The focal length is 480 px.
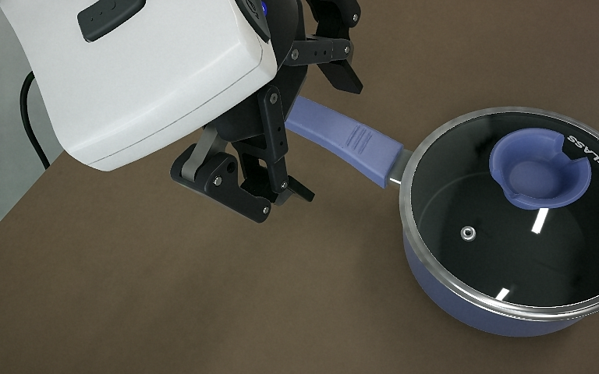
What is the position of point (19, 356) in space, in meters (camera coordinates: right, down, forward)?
(-0.258, 0.157, 0.439)

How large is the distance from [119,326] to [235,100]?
1.228 ft

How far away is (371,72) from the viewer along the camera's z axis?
53.6 cm

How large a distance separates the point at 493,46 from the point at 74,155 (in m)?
0.502

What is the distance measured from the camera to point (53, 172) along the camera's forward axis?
1.775 ft

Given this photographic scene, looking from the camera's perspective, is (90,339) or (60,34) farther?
(90,339)

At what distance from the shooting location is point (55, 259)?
48.4cm

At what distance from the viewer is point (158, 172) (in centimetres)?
51.6

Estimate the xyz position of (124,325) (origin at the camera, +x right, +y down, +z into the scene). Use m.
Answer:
(-0.161, 0.127, 0.437)

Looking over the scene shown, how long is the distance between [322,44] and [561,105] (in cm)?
33.0

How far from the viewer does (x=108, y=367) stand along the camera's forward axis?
0.420 m

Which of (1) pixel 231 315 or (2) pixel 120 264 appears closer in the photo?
(1) pixel 231 315

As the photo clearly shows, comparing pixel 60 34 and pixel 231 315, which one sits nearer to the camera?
pixel 60 34

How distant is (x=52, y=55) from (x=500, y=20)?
0.528 m

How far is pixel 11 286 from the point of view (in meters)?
0.477

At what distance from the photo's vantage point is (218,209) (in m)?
0.481

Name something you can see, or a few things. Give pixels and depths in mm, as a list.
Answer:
- clear lid (536,167): 325 mm

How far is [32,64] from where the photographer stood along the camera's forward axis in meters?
0.137
